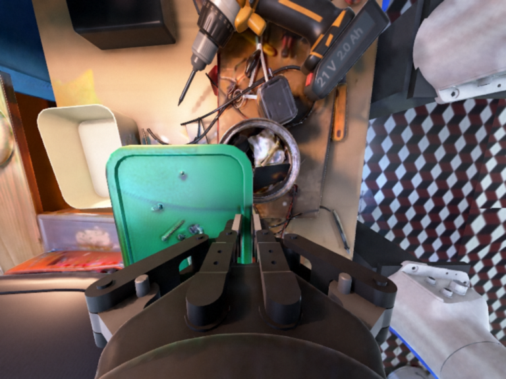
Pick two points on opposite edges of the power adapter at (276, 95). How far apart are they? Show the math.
True span ≈ 5.1 cm
Opposite edges: (257, 102), (291, 91)
Span in pixels = √((291 - 257)² + (102 - 91)²) = 36 px
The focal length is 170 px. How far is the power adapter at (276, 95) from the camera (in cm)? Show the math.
Depth = focal length · true span / span in pixels = 170 · 5.1 / 36 = 24.1 cm
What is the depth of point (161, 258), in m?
0.086
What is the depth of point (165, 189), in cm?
15.4
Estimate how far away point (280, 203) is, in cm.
32.9
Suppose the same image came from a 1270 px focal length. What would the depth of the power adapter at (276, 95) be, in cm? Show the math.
Depth = focal length · true span / span in pixels = 1270 · 5.1 / 36 = 179.9 cm
